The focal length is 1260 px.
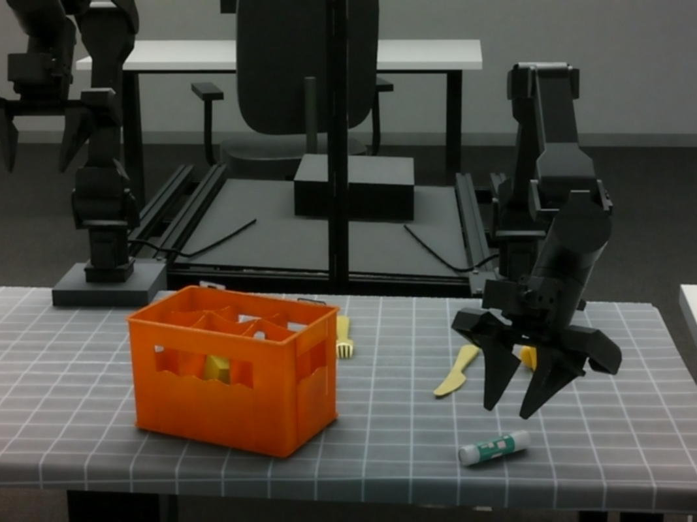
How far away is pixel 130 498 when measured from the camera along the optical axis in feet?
6.217

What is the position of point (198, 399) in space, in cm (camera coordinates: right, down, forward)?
(-15.9, 14.6, 133.5)

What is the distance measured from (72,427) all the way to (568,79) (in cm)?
68.9

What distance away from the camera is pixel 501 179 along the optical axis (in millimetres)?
2638

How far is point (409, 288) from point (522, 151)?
0.429 meters

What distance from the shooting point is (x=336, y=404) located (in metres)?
1.454

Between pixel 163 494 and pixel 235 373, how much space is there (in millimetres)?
675

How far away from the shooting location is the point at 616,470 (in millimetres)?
1276

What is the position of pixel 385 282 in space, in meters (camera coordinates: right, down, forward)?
(0.060, 0.035, 2.025)

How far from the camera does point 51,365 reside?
158.0 centimetres

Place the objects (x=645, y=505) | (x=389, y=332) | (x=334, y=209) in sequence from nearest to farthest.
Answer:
(x=645, y=505) < (x=389, y=332) < (x=334, y=209)

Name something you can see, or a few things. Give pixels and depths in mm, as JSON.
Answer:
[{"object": "orange cutlery holder", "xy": [270, 382], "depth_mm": 1290}, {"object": "yellow fork", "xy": [343, 327], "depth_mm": 1696}, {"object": "yellow knife", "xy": [452, 379], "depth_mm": 1517}]

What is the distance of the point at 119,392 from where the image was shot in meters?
1.492

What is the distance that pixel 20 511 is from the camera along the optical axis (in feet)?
9.115

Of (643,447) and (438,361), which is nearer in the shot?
(643,447)

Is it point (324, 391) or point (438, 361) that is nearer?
point (324, 391)

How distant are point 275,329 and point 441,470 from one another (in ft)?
0.757

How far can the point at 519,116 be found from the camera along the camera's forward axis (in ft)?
5.220
